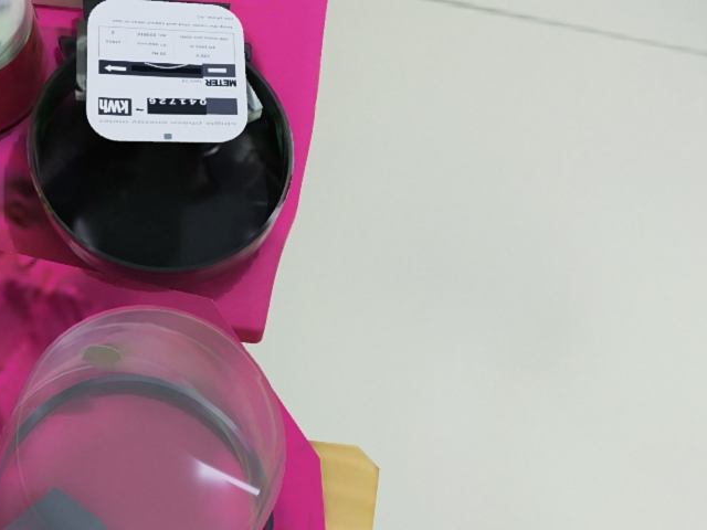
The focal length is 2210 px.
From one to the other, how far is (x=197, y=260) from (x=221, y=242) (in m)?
0.021

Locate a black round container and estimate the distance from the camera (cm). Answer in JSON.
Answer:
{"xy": [148, 115], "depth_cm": 134.4}

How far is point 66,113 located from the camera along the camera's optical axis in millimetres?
1476

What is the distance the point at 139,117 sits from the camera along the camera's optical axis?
134.2 cm

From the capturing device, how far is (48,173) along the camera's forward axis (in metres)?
1.452

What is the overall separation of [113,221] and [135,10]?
14.4cm

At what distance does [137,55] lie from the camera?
1.367 m

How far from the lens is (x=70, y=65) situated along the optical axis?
1.452 metres

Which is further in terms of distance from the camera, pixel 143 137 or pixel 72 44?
pixel 72 44

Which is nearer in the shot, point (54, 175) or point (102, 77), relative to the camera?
point (102, 77)

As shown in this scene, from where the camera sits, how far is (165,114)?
1.346 metres

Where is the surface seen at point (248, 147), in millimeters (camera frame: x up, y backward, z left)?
(79, -1481, 71)

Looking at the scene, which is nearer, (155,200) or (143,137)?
(143,137)

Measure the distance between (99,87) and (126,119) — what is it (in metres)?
0.028

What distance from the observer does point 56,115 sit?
58.05 inches

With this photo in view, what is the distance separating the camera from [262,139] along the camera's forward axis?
1.486m

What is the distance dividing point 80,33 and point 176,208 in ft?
0.430

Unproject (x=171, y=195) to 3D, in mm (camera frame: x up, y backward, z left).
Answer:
(45, -1456, 120)
